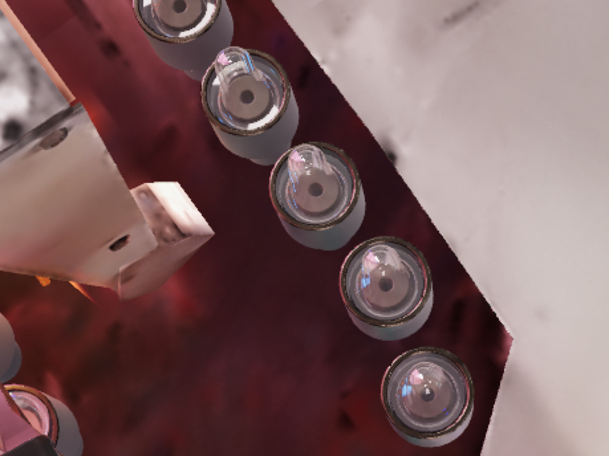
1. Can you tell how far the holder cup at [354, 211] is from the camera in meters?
0.806
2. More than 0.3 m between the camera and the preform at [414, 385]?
Yes.
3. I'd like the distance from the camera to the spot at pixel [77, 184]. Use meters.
0.639
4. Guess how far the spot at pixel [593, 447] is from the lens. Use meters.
0.838
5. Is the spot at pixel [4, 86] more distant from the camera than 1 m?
No.
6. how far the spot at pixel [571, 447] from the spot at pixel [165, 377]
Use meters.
0.193
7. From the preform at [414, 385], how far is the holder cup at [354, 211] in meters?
0.098
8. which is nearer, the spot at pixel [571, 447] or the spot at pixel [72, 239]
spot at pixel [72, 239]
